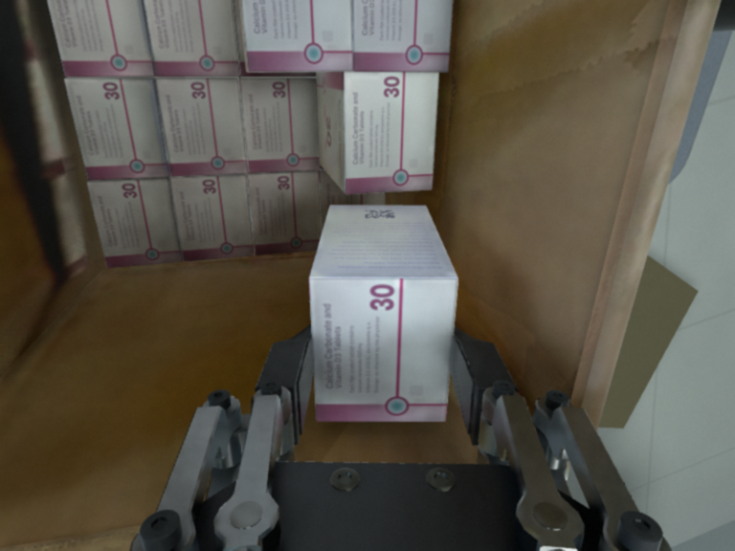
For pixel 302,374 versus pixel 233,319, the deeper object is pixel 233,319.
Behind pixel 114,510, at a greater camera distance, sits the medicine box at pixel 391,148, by 10.3 cm.
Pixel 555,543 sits 7.4 cm from the camera.
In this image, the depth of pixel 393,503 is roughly 9.0 cm.
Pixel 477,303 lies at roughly 23.2 cm from the camera.
